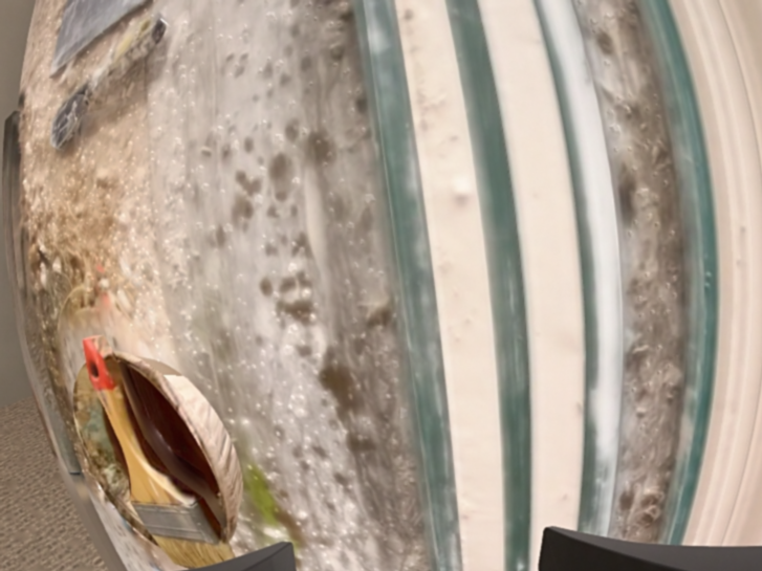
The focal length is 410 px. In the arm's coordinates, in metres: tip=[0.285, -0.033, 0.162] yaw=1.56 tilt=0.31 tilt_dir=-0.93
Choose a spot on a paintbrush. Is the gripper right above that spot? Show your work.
Paintbrush: at (192, 541)
Spot straight below the gripper: (471, 376)
Offset right in the picture ≈ -0.200 m
Offset up in the picture ≈ -0.150 m
Picture right, in the arm's axes = (cos(yaw), sin(yaw)) = (cos(1.56), sin(1.56)) = (0.011, 1.000)
Picture up, in the arm's axes = (-sin(yaw), cos(yaw)) = (-1.000, 0.011)
Move = offset right * picture right + offset up * picture up = -0.200 * (0.011, 1.000) + (-0.150) * (-1.000, 0.011) = (0.148, -0.202) m
Goal = tip + move = (0.285, -0.033) + (0.148, -0.202) = (0.433, -0.235) m
Length of the move = sqrt(0.148^2 + (-0.202)^2) = 0.250 m
Lined up (within 0.02 m)? 0.250 >= 0.02, so no
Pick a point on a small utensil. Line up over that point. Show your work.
Small utensil: at (133, 62)
Spot straight below the gripper: (471, 376)
Offset right in the picture ≈ -0.281 m
Offset up in the picture ≈ 0.240 m
Picture right, in the arm's axes = (cos(yaw), sin(yaw)) = (cos(1.56), sin(1.56)) = (0.011, 1.000)
Picture up, in the arm's axes = (-sin(yaw), cos(yaw)) = (-1.000, 0.011)
Move = offset right * picture right + offset up * picture up = -0.281 * (0.011, 1.000) + 0.240 * (-1.000, 0.011) = (-0.243, -0.278) m
Goal = tip + move = (0.285, -0.033) + (-0.243, -0.278) = (0.042, -0.311) m
Length of the move = sqrt((-0.243)^2 + (-0.278)^2) = 0.369 m
Already lined up (within 0.02 m)? 0.369 >= 0.02, so no
